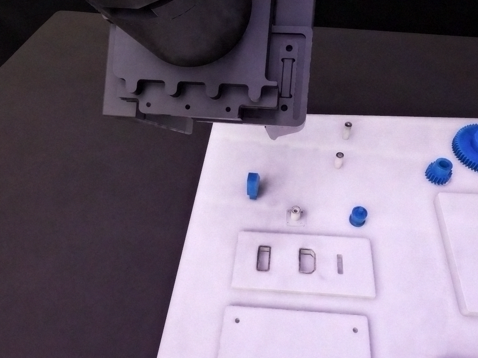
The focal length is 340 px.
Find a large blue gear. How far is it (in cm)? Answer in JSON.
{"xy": [467, 144], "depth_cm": 35.3}
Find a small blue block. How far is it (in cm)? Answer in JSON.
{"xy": [252, 189], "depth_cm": 32.5}
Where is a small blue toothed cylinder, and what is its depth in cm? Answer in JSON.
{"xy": [434, 174], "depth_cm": 33.3}
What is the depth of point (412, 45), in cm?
48.4
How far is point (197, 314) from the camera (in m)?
0.276
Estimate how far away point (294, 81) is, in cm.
16.9
